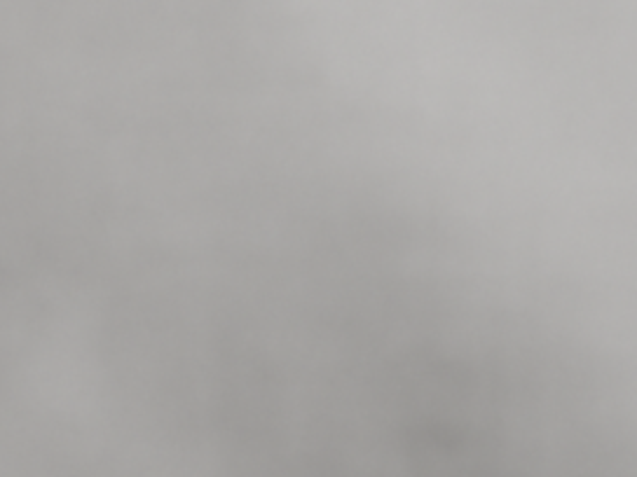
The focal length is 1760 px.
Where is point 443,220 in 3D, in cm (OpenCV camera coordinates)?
(1.6, -0.2, 21.9)

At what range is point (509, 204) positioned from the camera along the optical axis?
21.8cm

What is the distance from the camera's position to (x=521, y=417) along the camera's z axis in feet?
0.747

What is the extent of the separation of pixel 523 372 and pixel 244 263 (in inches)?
1.52

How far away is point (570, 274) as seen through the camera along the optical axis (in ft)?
0.724

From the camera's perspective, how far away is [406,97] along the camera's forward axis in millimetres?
214

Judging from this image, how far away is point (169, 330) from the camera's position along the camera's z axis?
0.225m

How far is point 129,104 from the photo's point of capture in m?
0.215

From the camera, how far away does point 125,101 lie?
215mm

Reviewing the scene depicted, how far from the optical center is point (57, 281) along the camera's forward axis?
0.733 ft

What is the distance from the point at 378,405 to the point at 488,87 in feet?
0.146

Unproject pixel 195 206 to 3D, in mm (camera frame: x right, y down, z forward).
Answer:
(-15, -4, 219)

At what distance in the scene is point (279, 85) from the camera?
0.701ft

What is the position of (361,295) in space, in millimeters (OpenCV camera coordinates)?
(6, 7, 223)
